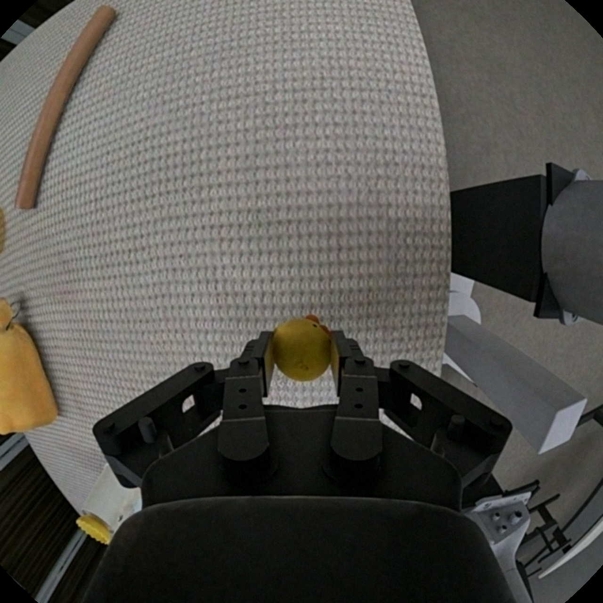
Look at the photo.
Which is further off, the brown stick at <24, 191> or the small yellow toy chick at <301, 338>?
The brown stick.
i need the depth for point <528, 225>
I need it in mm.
About 223 mm.
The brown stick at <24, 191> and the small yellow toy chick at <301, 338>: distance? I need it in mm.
About 351 mm.
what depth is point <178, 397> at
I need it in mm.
About 89 mm.
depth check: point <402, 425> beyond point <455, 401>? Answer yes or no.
Yes.
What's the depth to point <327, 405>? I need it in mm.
About 87 mm.
